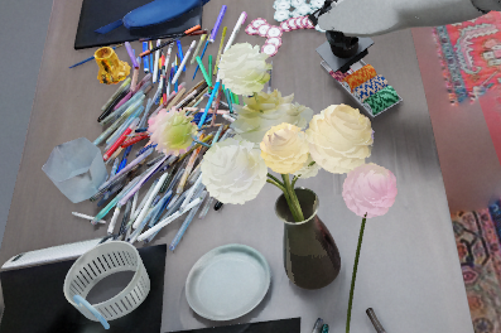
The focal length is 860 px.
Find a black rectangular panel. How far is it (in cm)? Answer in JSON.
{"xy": [32, 312], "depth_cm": 158.7}
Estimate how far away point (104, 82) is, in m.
1.983
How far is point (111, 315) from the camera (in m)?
1.557
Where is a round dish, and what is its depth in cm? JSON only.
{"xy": [230, 289], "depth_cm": 156.0}
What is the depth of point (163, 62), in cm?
197.9
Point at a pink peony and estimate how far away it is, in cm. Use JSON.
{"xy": [361, 188], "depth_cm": 128.2}
